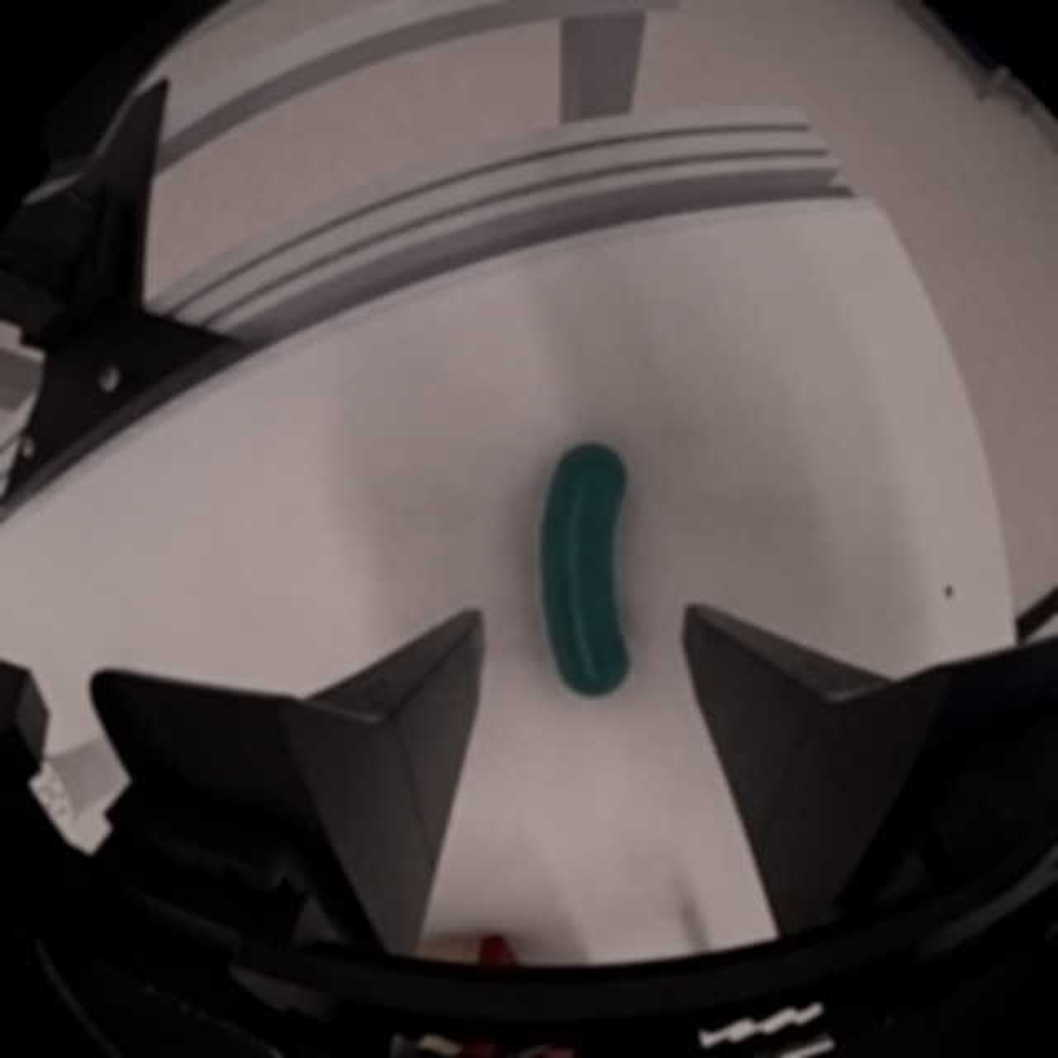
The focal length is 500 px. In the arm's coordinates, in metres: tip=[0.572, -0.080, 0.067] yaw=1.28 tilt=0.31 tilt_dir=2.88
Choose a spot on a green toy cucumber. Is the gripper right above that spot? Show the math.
Green toy cucumber: at (571, 572)
Spot straight below the gripper: (579, 614)
Error right in the picture ~ -0.002 m
Error up in the picture ~ 0.011 m
Picture right, in the arm's axes = (cos(yaw), sin(yaw)) = (cos(1.28), sin(1.28)) = (0.287, 0.958)
Picture up, in the arm's axes = (-sin(yaw), cos(yaw)) = (-0.958, 0.287)
Move = error right * picture right + error up * picture up = -0.002 * (0.287, 0.958) + 0.011 * (-0.958, 0.287) = (-0.011, 0.001) m
Target = tip + move = (0.572, -0.080) + (-0.011, 0.001) = (0.561, -0.079) m
Length of the move = sqrt((-0.011)**2 + 0.001**2) = 0.011 m
Lined up (within 0.02 m)? 0.011 < 0.02, so yes
